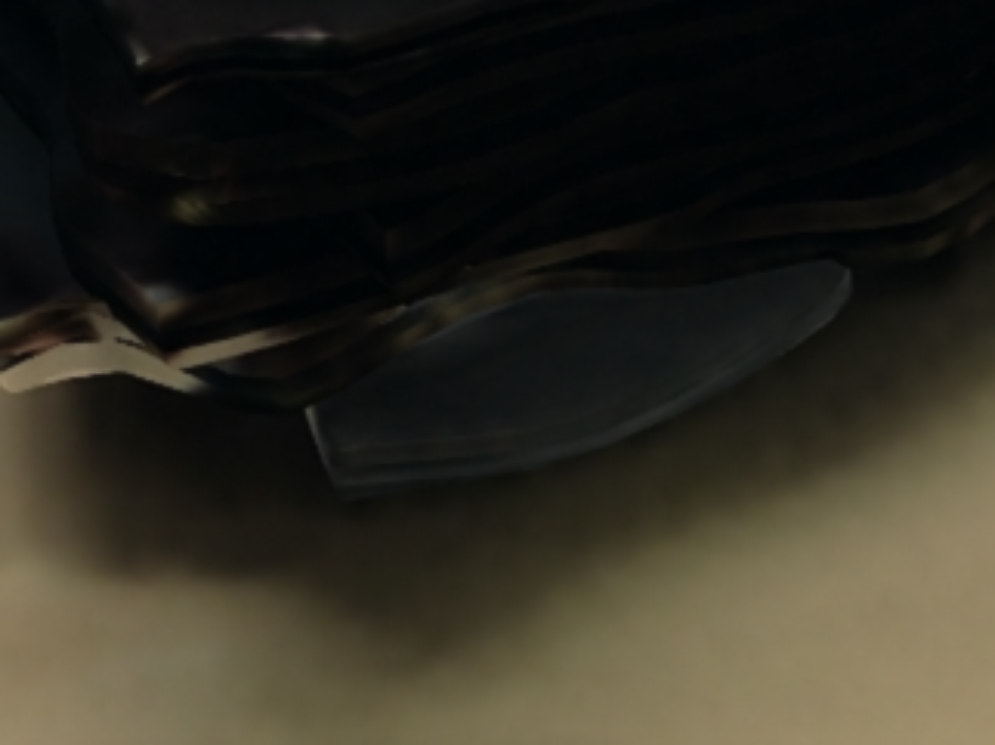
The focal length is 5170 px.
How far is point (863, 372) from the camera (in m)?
0.862
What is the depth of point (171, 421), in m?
0.879
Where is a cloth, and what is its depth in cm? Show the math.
Location: (533, 381)
Endpoints: (321, 451), (849, 275)
Span in pixels = √((849 − 321)² + (451 − 275)²) = 557 px
Physical span ≈ 9.5 cm
Distance = focal length × physical span / span in pixels = 5170 × 9.5 / 557 = 88.2 cm
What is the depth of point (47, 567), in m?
0.853
